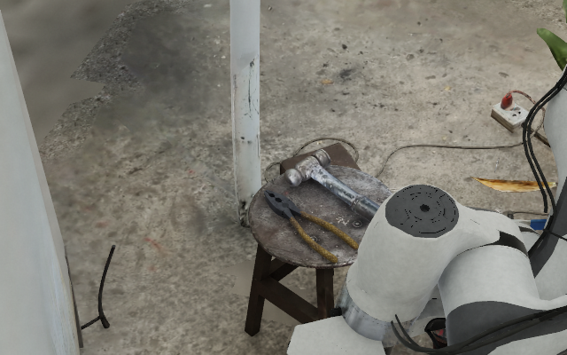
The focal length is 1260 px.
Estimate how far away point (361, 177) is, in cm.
205.0
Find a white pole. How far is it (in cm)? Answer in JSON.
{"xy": [246, 54], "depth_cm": 207.4}
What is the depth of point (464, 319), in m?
1.220
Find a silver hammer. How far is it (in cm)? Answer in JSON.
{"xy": [314, 166], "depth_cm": 202.9}
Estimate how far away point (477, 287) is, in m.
1.234
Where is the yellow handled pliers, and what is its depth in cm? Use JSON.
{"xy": [283, 209], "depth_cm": 197.8}
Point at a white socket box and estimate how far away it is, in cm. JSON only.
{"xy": [508, 114], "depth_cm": 251.7}
